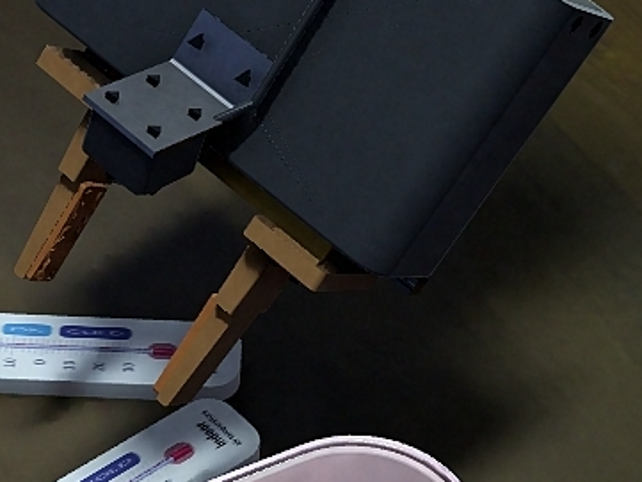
[INFO] depth at pixel (335,418) (mm): 653
[INFO] pixel (537,289) camera range (mm): 705
[INFO] distant one of pixel (475,24), pixel (56,248): pixel (56,248)
[INFO] pixel (244,262) observed depth (mm): 546
